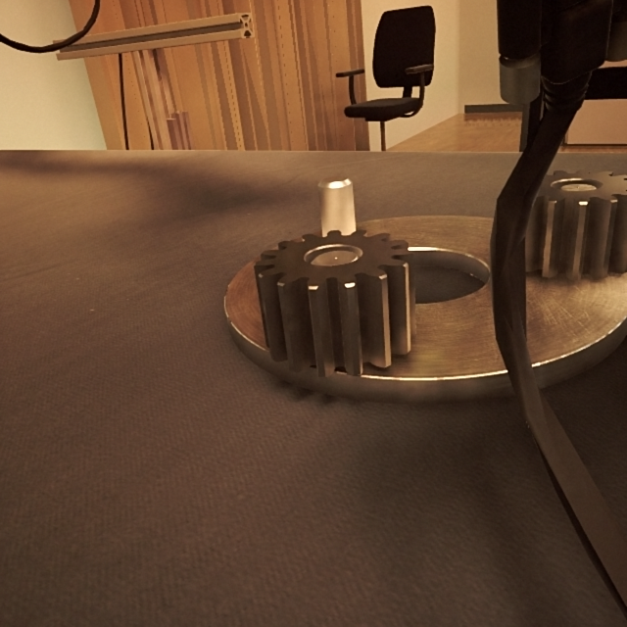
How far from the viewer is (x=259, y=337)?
0.553ft

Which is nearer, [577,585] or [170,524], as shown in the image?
[577,585]

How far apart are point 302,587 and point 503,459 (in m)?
0.052

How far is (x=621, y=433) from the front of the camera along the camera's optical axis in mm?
127

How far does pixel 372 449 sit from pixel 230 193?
0.904 feet

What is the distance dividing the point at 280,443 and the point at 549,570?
63 millimetres

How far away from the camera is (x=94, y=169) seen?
1.667 feet

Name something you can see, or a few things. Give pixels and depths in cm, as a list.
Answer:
- gear (321, 329): 13.6 cm

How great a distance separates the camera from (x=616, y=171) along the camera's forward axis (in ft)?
1.064

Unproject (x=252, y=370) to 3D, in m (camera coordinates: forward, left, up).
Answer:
(0.167, 0.018, -0.017)

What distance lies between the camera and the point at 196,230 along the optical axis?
30.4 cm

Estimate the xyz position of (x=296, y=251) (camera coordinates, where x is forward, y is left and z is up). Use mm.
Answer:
(155, 5, 17)

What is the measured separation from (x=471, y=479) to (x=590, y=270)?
3.81 inches

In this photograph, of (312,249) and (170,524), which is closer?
(170,524)

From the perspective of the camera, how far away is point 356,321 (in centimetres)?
13.5

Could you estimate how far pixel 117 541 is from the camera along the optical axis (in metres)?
0.113

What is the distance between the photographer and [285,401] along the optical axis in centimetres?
15.1

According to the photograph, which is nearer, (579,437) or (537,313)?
(579,437)
